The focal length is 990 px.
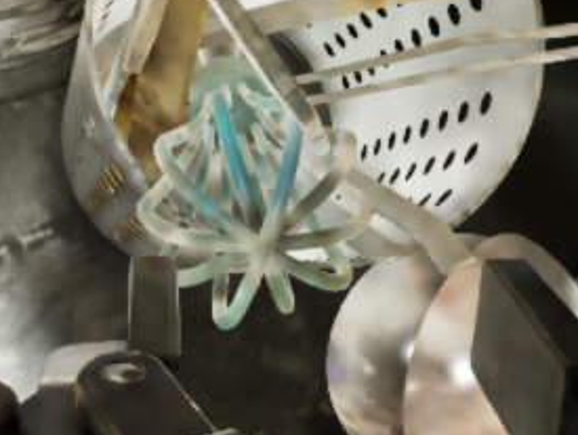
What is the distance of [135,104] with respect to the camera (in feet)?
1.075

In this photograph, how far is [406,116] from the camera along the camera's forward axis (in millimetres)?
356

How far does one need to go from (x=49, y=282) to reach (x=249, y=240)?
0.224 metres

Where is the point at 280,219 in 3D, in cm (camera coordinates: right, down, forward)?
(-0.2, 0.0, 20.2)

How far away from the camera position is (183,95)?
0.314 metres

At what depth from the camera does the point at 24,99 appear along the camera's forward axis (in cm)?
41.0

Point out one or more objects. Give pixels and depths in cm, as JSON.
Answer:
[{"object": "whisk", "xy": [242, 118], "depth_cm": 29.6}, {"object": "grey utensil", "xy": [274, 74], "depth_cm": 17.8}]

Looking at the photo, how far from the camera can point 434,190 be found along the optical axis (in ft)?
0.996

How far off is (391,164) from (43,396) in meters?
0.247

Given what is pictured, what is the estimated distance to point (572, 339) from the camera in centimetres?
14.6

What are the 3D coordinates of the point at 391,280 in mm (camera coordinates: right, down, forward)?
(25, 15, 247)

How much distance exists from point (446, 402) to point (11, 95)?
0.832 ft

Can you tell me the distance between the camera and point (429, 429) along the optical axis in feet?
0.749

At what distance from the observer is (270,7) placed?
1.087 feet
